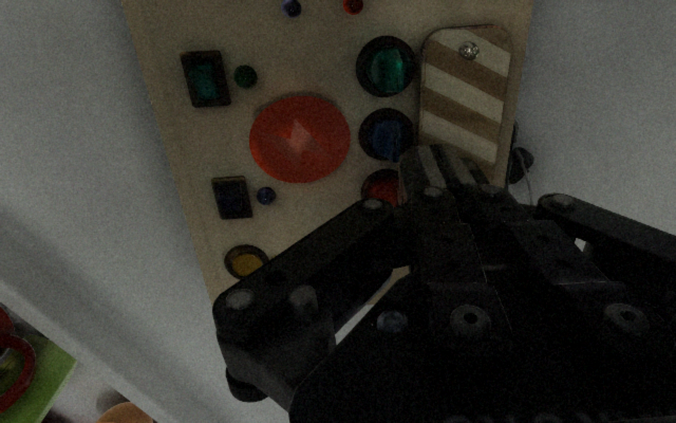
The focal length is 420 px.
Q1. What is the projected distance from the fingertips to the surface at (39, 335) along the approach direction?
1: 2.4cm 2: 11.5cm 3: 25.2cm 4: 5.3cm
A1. 4

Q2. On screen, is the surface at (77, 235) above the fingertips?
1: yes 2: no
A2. 2

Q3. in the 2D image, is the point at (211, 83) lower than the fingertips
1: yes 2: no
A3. 2

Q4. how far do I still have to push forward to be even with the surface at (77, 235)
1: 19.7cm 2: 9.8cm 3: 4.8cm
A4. 3

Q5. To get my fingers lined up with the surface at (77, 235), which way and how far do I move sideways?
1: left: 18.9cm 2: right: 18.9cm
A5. 1

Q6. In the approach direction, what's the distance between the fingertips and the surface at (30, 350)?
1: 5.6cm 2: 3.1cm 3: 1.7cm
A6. 2

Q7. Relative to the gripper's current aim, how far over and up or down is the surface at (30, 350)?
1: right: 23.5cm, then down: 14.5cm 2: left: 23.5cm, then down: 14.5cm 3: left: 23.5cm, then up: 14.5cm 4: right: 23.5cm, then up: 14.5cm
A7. 2

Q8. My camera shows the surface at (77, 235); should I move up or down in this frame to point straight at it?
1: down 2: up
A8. 1

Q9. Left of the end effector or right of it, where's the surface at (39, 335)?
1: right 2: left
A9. 2

